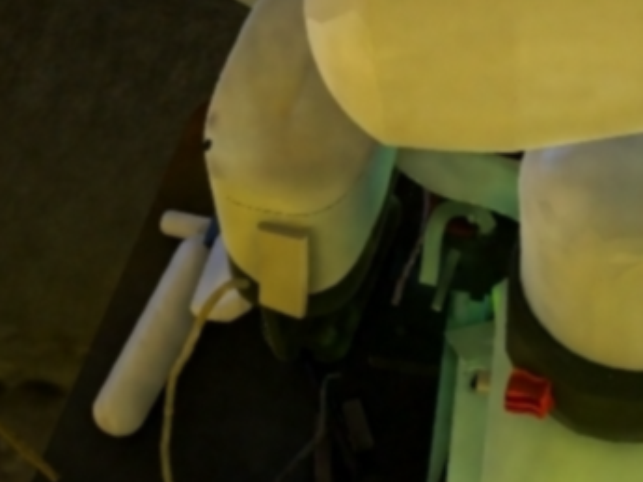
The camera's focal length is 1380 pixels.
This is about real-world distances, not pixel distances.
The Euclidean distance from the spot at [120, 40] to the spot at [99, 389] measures 125.6 cm.
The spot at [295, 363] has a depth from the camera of 84.2 cm.
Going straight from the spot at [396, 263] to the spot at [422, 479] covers 14.1 cm.
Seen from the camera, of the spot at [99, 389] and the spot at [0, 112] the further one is the spot at [0, 112].
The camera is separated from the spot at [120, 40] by 203.5 cm.
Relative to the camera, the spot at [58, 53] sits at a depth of 203.5 cm.
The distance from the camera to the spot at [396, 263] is 85.7 cm.
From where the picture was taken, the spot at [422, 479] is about 78.9 cm away.
